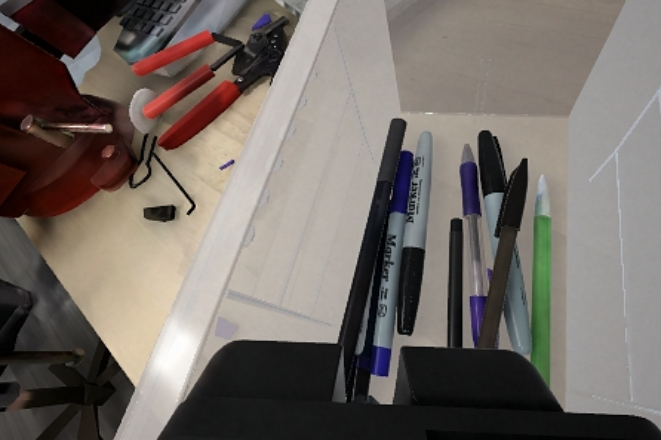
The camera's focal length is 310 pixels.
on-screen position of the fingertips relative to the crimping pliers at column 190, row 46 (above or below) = Below.
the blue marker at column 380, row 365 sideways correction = Right: 0.8 cm.
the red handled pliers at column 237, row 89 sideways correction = Left: 12.5 cm.
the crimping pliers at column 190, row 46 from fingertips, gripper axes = Left: 17.8 cm; up: 18.7 cm; forward: 23.3 cm.
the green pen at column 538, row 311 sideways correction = Right: 8.7 cm.
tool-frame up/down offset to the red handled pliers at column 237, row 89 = Up: 14.6 cm.
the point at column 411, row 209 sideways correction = Right: 2.7 cm.
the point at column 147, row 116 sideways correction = Left: 20.7 cm.
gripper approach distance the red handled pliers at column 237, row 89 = 20.9 cm.
